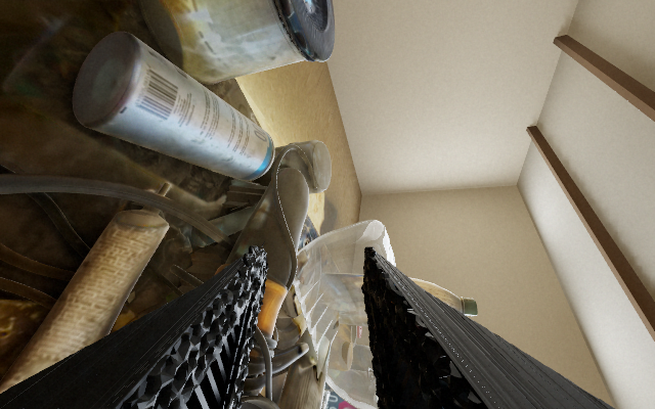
**Along the gripper's forward direction, how far do the fingertips have left to the white spray can at pixel (120,66)?
[A] 472 millimeters
[B] 107 millimeters
[C] 288 millimeters
[D] 175 millimeters**
B

**What's the distance from the claw tips to the dark disc at pixel (314,33)?
[A] 1912 millimeters
[B] 432 millimeters
[C] 206 millimeters
[D] 909 millimeters**
C

**how far r the fingers from the spot at pixel (221,11)
[A] 381 millimeters
[B] 669 millimeters
[C] 217 millimeters
[D] 123 millimeters**
C

**Which one's closer to my fingers, the spot at pixel (239,174) or the spot at pixel (159,103)?
[A] the spot at pixel (239,174)
[B] the spot at pixel (159,103)**
B

**Camera view: the white spray can at pixel (120,66) left or right of the gripper?
[A] right
[B] left**
B

**Figure out if the end effector must move up or down in its own image frame to point at the white spray can at pixel (120,66).
[A] up
[B] down**
A

